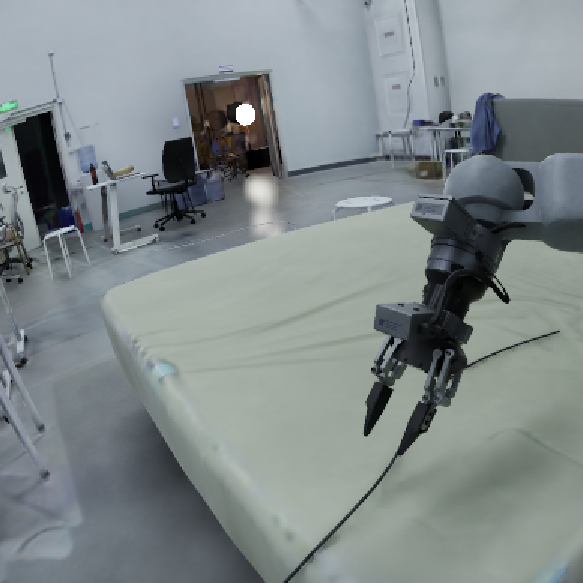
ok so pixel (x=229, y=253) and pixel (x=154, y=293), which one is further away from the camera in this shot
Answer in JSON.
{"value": "pixel (x=229, y=253)"}
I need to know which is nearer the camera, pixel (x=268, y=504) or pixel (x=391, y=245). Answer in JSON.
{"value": "pixel (x=268, y=504)"}
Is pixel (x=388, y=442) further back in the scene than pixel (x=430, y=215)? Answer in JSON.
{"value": true}
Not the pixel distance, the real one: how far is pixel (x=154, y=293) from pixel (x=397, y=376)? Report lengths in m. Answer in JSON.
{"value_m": 1.009}
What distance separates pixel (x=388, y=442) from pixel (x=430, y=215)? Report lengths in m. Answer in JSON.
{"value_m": 0.309}
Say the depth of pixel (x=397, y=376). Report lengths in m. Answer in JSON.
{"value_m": 0.488}
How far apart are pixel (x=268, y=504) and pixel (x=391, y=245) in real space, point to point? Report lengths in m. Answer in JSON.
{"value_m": 1.073}
